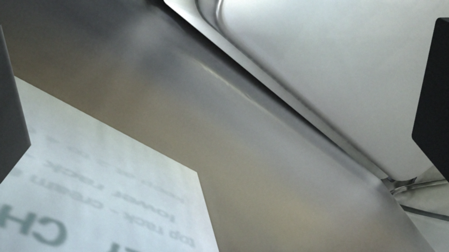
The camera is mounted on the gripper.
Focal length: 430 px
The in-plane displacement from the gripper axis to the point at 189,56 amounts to 3.2 cm to the left and 10.4 cm down.
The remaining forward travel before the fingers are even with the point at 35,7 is 18.7 cm.
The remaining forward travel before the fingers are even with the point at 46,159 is 6.2 cm.
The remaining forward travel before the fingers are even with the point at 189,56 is 34.3 cm.
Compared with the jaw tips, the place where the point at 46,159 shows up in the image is lower.
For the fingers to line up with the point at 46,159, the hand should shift 7.1 cm to the left.
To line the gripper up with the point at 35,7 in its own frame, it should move 11.6 cm to the left and 2.2 cm down.
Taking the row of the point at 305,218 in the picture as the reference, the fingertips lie above it.
